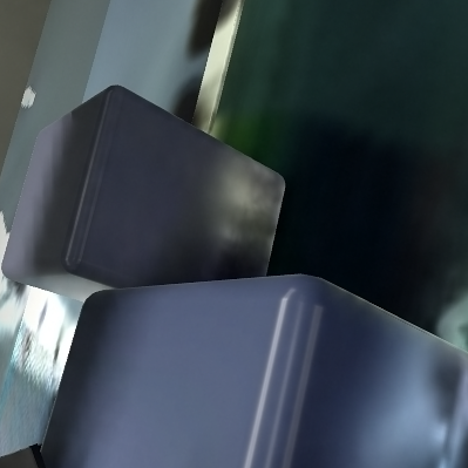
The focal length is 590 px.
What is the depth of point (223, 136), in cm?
66.2
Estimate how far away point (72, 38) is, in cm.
137.6
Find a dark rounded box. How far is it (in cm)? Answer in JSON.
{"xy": [137, 223], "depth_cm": 45.1}
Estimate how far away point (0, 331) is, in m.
1.227
